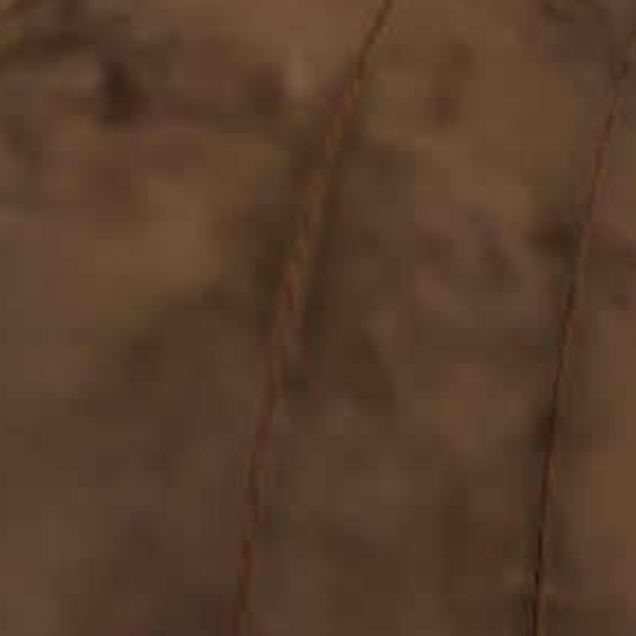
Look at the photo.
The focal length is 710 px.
Question: What's the distance from my viewpoint to the point at column 575, row 433, in m? Tell me briefly.
Answer: Somewhere near 0.150 metres.

Question: How far is the point at column 103, row 404 from me, looking through this camera, in m? Tell me briefly.
Answer: 0.138 metres.

Question: what depth is the point at column 129, row 422 at
[m] Tell me briefly.
Answer: The depth is 0.139 metres.

Question: Give me the direct distance from the point at column 129, row 422 to the point at column 368, row 415. [m] Tell me briefly.
Answer: The distance is about 0.049 metres.

